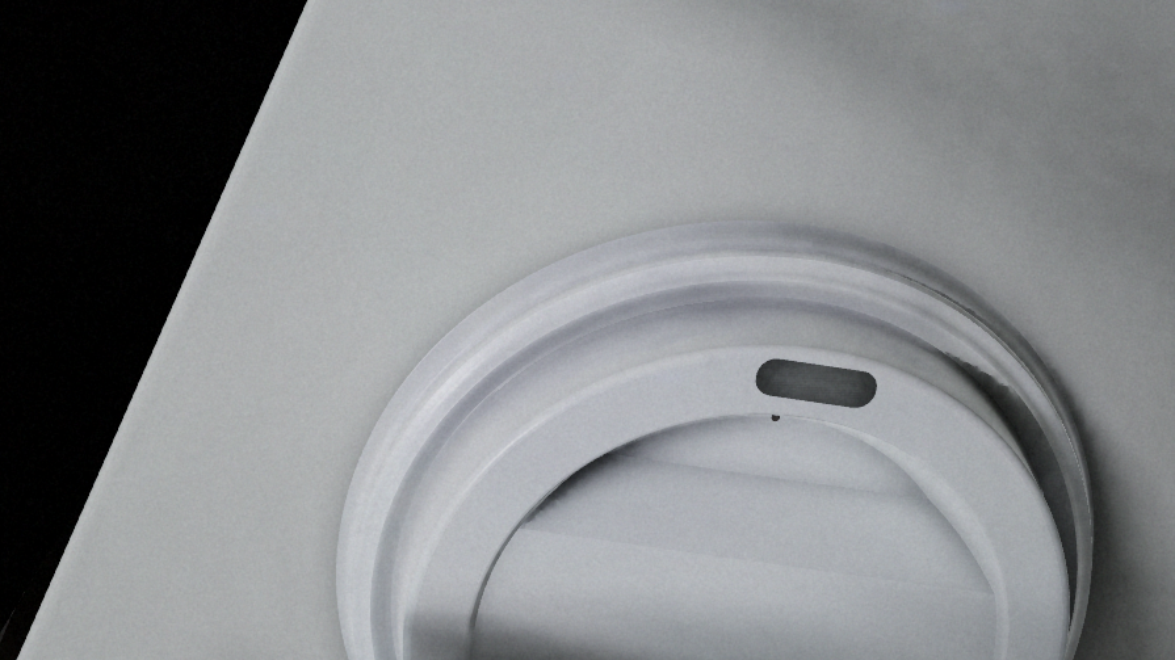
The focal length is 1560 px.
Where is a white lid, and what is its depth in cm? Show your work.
Pixel: (532, 546)
Endpoints: (336, 567), (1092, 567)
Span in pixels = 1092 - 336 = 756 px
True span ≈ 8.9 cm
Depth = focal length × true span / span in pixels = 1560 × 8.9 / 756 = 18.4 cm
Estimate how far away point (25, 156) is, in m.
1.026
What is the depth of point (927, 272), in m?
0.176
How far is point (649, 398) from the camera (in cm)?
16.2
